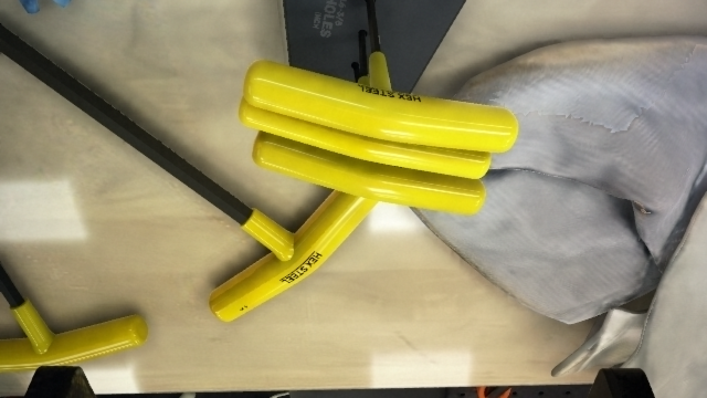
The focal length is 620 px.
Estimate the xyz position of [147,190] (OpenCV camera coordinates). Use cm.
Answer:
(-11.2, -0.4, 33.4)

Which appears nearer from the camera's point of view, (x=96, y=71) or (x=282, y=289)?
(x=96, y=71)

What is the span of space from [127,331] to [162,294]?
0.03 metres

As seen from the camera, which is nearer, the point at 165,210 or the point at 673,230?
the point at 673,230

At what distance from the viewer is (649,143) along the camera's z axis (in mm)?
274

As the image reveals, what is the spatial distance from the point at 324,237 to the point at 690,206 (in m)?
0.19

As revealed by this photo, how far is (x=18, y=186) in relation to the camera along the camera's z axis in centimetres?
33.2

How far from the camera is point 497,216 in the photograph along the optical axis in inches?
12.02

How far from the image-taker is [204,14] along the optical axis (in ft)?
0.92

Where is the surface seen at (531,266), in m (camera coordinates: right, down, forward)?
(0.099, 0.038, 0.341)

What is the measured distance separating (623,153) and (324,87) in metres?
0.17

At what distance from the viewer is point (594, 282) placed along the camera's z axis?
0.34m

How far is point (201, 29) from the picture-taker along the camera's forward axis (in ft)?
0.93

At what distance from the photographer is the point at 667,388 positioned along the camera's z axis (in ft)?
1.14

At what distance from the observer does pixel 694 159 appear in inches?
11.30

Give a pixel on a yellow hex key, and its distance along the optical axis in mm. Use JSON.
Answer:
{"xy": [363, 108], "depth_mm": 167}

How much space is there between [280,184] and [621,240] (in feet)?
0.59

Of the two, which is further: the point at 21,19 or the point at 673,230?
the point at 673,230
